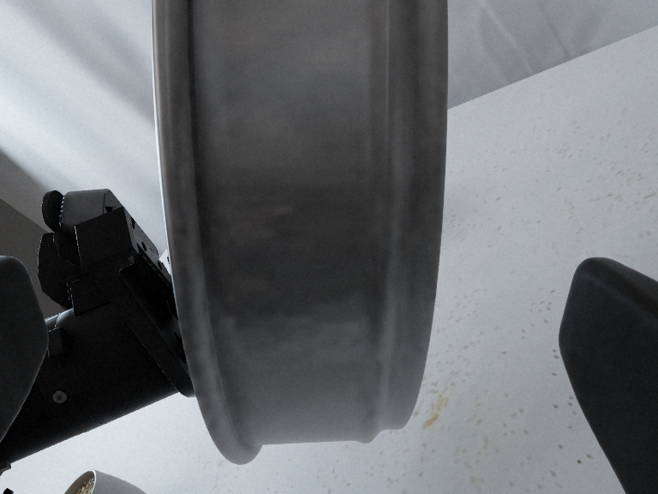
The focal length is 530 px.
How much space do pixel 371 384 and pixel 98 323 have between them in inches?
6.55

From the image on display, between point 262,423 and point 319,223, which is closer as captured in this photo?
point 319,223

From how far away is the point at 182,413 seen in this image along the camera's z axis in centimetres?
61.4

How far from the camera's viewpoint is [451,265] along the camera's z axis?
1.500 feet

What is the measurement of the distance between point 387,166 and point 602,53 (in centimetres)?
52.0

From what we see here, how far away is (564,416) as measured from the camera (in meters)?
0.301

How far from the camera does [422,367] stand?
0.113 meters

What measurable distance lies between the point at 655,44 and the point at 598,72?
0.048m

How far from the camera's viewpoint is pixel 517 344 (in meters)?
0.356

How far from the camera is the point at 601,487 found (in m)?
0.264

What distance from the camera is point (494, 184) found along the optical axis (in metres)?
0.490

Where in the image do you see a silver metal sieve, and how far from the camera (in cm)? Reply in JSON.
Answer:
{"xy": [250, 221], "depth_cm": 9.1}

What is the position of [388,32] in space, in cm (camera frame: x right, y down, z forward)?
(1.0, -3.4, 8.5)

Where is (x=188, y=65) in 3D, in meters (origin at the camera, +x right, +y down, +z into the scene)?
(-0.022, -0.029, 0.085)

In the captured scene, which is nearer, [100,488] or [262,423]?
[262,423]

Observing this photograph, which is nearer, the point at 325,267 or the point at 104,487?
the point at 325,267

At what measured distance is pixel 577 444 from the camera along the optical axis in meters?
0.285

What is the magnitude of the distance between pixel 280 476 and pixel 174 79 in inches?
16.06
